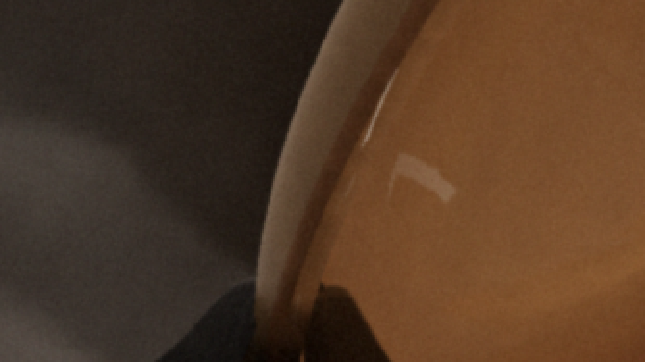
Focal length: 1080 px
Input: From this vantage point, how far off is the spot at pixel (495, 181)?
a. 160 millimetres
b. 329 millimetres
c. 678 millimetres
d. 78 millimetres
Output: a
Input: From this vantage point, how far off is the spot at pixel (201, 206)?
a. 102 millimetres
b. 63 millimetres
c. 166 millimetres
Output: c
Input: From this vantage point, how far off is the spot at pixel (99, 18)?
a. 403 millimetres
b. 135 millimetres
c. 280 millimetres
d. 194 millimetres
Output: b
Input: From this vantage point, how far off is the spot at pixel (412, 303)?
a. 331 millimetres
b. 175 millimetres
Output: b
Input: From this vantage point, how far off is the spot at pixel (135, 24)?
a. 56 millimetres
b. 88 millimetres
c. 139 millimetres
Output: c
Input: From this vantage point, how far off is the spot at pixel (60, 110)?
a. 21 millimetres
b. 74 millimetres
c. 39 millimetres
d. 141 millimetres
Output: d
